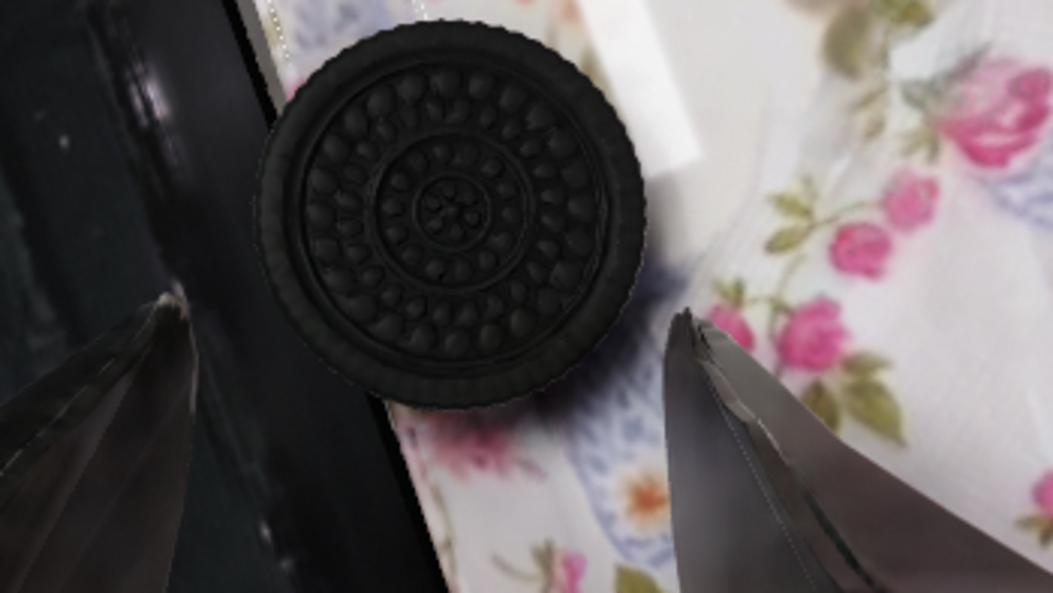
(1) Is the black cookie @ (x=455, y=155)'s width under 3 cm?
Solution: No.
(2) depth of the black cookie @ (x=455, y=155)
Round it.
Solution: 6 in.
